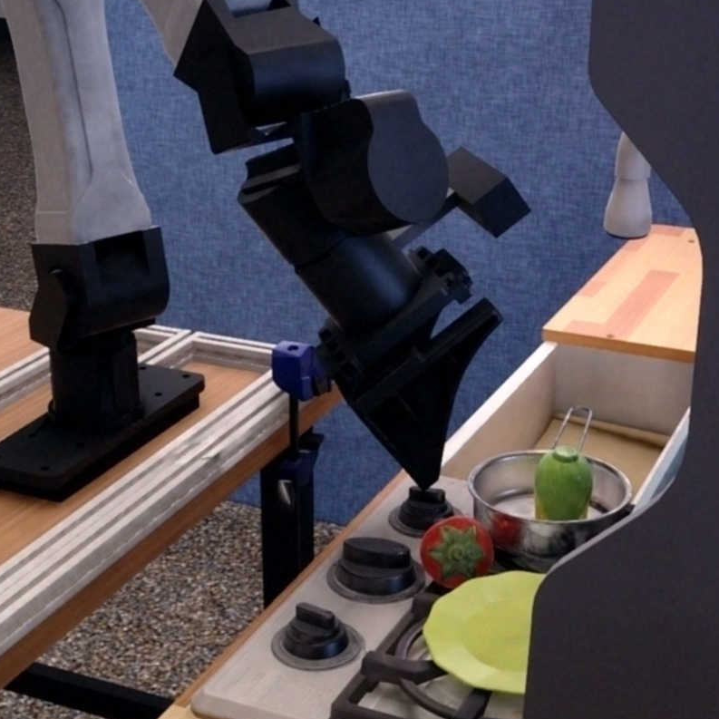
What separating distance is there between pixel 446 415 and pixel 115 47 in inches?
46.98

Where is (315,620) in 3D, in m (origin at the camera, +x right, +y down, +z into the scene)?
(-0.024, 0.139, 0.742)

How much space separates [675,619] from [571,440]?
703mm

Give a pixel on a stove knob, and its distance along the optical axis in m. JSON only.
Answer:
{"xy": [386, 574], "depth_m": 0.799}

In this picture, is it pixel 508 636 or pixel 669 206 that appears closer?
pixel 508 636

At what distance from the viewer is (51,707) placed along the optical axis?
161.3 centimetres

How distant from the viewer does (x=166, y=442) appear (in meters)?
1.029

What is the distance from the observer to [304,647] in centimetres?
73.5

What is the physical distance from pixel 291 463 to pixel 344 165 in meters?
0.393

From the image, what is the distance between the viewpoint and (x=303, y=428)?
1101 millimetres

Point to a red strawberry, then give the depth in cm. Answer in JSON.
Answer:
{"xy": [464, 538], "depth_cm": 77.6}

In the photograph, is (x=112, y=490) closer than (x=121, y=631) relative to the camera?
Yes

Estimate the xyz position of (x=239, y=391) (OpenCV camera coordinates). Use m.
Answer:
(-0.096, 0.026, 1.121)

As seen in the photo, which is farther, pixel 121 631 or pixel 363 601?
pixel 121 631

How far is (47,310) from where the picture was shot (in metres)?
0.949

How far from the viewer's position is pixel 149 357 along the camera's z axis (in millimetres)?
1143

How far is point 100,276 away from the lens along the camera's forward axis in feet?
3.051

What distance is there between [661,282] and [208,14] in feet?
2.448

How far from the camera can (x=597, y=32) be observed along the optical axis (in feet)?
1.586
